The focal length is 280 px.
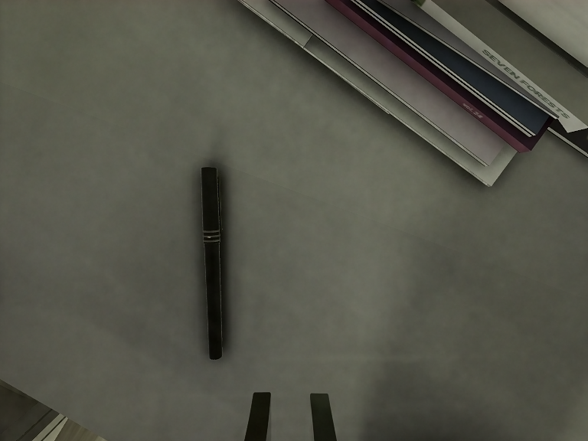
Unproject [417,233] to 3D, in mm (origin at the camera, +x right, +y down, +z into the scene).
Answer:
(90, 10, 200)

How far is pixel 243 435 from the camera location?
8.24 inches

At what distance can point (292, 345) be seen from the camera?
0.205 metres

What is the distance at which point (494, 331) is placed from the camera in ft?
0.681

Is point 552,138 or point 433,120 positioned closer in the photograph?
point 433,120

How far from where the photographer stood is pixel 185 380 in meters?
0.205

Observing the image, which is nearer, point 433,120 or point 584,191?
point 433,120

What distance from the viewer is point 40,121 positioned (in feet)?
0.618

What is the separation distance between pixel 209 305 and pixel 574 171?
0.278 metres

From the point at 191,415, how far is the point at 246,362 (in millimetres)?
59

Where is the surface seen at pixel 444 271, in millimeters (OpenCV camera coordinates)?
(111, 37, 203)

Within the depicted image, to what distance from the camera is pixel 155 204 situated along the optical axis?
19.4cm

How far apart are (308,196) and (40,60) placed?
0.663 ft

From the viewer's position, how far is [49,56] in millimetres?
185

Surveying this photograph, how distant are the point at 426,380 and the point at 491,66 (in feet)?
0.705

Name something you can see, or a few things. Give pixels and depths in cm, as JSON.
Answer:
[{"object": "blue magazine", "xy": [439, 53], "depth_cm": 15.6}, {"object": "lilac magazine", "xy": [365, 52], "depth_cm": 16.8}, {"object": "thin book", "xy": [530, 53], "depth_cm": 14.9}, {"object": "thin magazine", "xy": [461, 48], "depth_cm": 15.4}, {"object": "purple magazine", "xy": [526, 143], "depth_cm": 16.7}, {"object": "black pen", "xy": [210, 249], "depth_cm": 18.7}]

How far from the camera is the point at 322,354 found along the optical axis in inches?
8.10

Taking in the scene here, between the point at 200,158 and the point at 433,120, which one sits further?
the point at 200,158
